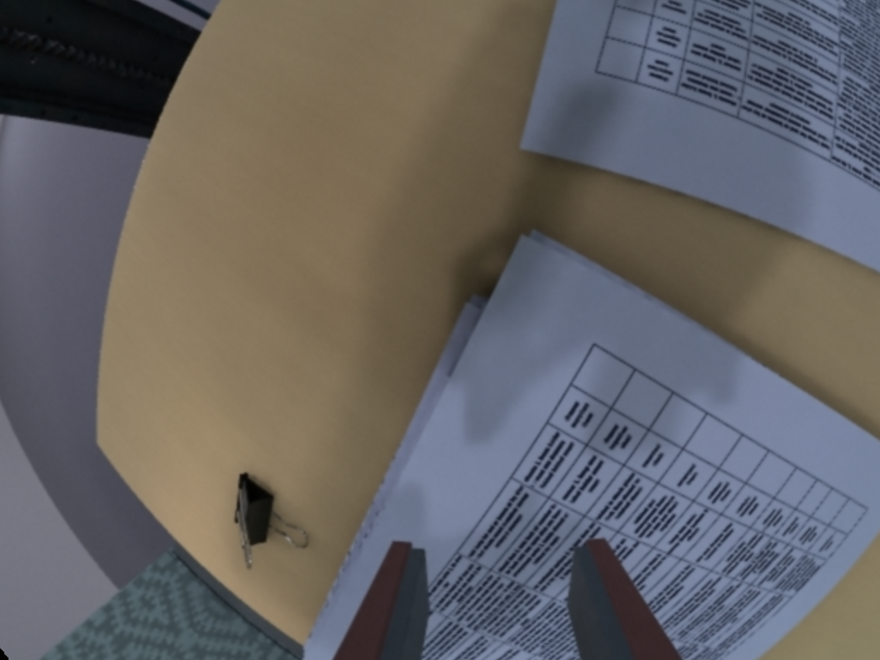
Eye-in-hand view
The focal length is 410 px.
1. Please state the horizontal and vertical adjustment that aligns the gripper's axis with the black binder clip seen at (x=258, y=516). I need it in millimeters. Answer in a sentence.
To center the black binder clip seen at (x=258, y=516) on the tool axis, the gripper moves 122mm left and 55mm down.
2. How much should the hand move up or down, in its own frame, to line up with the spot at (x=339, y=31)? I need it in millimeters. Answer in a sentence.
The TCP, moving up or down in the end effector's frame to center on the spot at (x=339, y=31), needs to go 176mm up.
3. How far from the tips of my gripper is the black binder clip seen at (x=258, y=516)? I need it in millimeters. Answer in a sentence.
The distance separating the black binder clip seen at (x=258, y=516) from the fingertips is 164mm.
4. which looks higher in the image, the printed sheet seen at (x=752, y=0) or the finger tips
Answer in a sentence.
In the image, the printed sheet seen at (x=752, y=0) appears higher than the finger tips.
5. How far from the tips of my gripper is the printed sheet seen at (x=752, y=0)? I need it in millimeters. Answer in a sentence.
The distance separating the printed sheet seen at (x=752, y=0) from the fingertips is 213mm.
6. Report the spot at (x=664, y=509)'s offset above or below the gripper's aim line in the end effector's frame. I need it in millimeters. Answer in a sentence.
The up/down offset of the spot at (x=664, y=509) from the tool axis, in the tool frame, is 14mm down.
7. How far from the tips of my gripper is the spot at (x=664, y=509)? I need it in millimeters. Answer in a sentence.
The distance separating the spot at (x=664, y=509) from the fingertips is 79mm.
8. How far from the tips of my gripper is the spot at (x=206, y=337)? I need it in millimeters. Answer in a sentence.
The distance separating the spot at (x=206, y=337) from the fingertips is 180mm.
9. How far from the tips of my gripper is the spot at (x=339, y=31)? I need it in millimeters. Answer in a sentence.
The distance separating the spot at (x=339, y=31) from the fingertips is 202mm.
